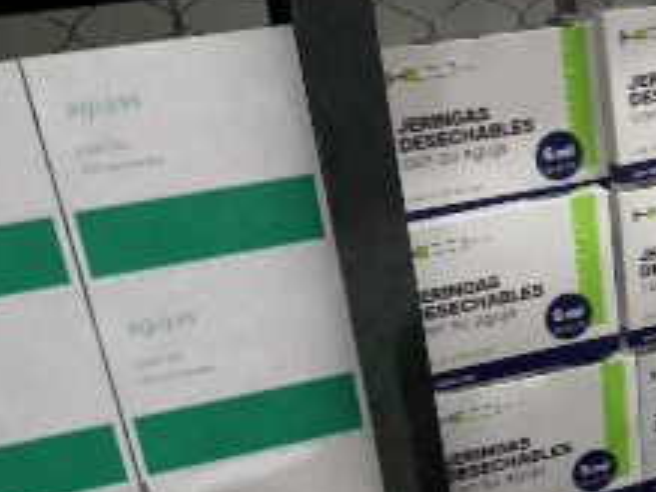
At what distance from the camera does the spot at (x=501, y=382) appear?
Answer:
approx. 773 millimetres
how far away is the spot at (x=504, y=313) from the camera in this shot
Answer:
approx. 758 millimetres
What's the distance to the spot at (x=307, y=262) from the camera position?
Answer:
approx. 699 millimetres
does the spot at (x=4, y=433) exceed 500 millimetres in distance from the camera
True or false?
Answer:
true
